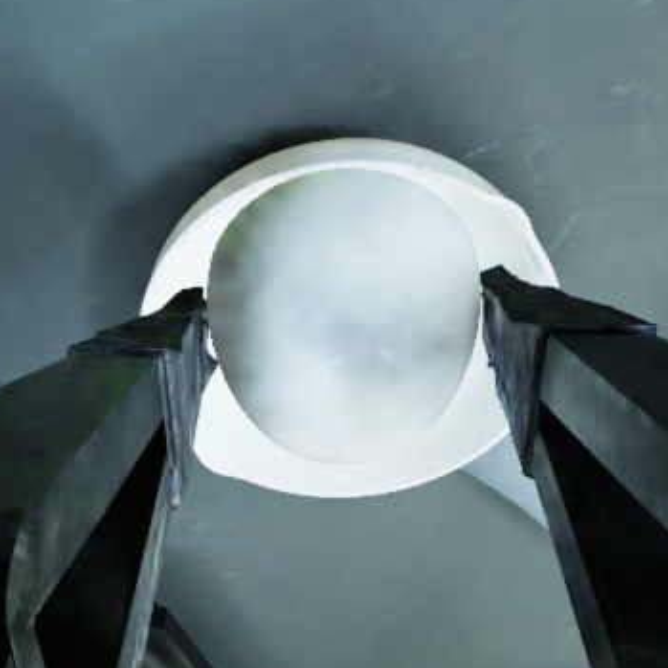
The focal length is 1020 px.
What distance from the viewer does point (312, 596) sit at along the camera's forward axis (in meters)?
0.394

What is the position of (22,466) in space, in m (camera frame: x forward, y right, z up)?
(0.090, -0.028, -0.012)

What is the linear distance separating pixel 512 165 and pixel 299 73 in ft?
0.213

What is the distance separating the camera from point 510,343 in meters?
0.139

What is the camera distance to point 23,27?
255 mm

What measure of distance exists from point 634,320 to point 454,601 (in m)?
0.293

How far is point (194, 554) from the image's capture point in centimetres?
37.7

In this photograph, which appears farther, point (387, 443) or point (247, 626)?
point (247, 626)

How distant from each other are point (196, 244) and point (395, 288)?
0.166 metres

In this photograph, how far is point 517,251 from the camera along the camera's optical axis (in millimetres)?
285

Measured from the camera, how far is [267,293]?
12.8 centimetres

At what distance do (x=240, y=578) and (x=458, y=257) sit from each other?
27.6 cm

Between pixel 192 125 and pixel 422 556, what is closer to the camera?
pixel 192 125

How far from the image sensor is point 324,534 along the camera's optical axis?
1.224 ft

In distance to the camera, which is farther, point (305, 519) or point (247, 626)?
point (247, 626)

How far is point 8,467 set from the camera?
89mm

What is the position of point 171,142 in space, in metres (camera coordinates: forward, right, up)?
(0.275, -0.044, 0.052)

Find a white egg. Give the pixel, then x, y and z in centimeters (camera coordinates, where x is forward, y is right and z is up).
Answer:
(322, 360), at (12.4, -0.1, -0.3)
